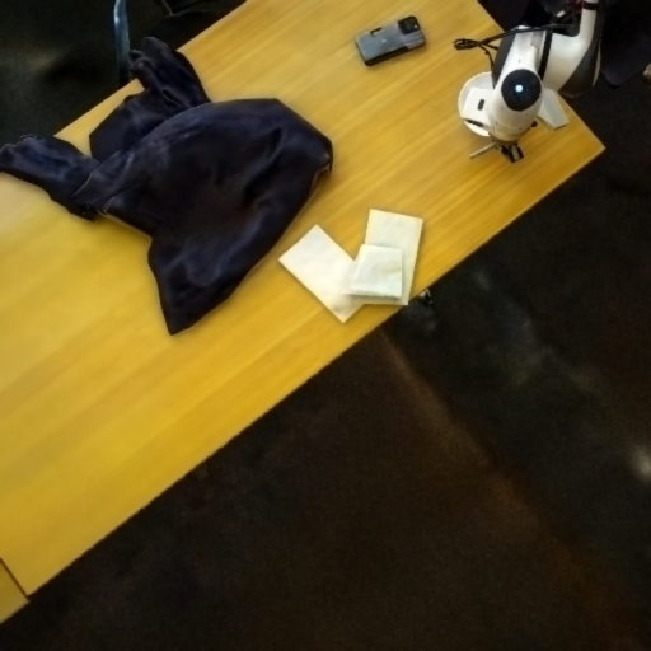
the white paper at (317, 262) further than 5.1 m from cam
[A] Yes [B] No
[B] No
the paper towel at (382, 232) further than 1.5 m from cam
[A] Yes [B] No
[A] Yes
the phone at (403, 38) further than 0.9 m from cam
[A] Yes [B] No
[A] Yes
the spot at (94, 33) further than 2 m from cam
[A] Yes [B] No
[A] Yes
the navy jacket at (198, 207) further than 1 m from cam
[A] No [B] Yes
[B] Yes
the spot at (365, 191) further than 0.9 m from cam
[A] Yes [B] No
[A] Yes
